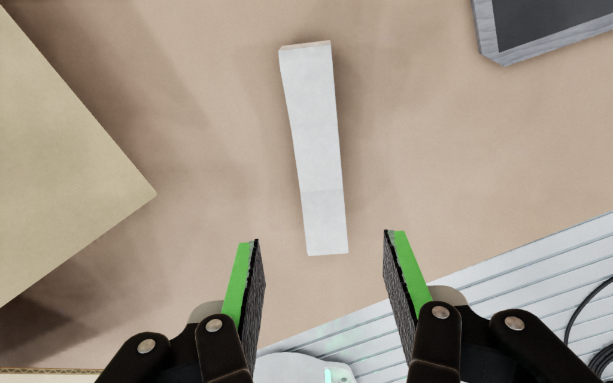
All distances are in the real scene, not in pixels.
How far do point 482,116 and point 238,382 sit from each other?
0.189m

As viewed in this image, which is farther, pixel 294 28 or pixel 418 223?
pixel 418 223

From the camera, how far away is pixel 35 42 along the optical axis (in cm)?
20.5

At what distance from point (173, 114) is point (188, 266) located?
0.366ft

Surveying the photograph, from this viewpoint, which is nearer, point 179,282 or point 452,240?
point 452,240

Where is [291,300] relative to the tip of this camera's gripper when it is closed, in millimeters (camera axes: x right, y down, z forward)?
(-18, 54, 123)

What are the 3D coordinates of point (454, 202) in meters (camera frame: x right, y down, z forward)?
(0.093, 0.007, 0.240)

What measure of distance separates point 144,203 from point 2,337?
0.748 feet

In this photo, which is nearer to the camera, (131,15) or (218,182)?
(131,15)

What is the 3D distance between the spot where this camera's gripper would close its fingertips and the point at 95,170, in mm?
122

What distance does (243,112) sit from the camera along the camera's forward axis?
218 mm

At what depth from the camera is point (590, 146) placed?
219 mm

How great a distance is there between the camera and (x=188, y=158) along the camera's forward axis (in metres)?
0.233

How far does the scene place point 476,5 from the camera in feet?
0.601

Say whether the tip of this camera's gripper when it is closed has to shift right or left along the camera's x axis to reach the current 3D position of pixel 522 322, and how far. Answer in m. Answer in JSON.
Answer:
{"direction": "right", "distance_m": 0.053}

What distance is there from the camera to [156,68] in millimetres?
208

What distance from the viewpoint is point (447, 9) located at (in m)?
0.189

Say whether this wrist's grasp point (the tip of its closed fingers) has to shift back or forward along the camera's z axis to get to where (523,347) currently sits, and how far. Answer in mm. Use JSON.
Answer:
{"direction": "back", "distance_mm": 63}

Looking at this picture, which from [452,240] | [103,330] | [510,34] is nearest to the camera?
[510,34]

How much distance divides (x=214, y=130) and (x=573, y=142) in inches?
8.16

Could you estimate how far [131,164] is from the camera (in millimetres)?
198

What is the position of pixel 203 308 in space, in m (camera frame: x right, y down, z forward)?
(-0.035, 0.039, 0.128)

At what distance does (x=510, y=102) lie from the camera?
8.24 inches

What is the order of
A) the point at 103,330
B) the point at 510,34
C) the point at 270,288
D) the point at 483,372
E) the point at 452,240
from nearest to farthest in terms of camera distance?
the point at 483,372, the point at 510,34, the point at 452,240, the point at 270,288, the point at 103,330

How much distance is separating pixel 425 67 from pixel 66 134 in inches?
7.23

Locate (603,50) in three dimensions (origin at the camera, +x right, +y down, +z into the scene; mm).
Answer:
(152, -72, 195)

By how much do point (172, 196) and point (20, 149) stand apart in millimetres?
86
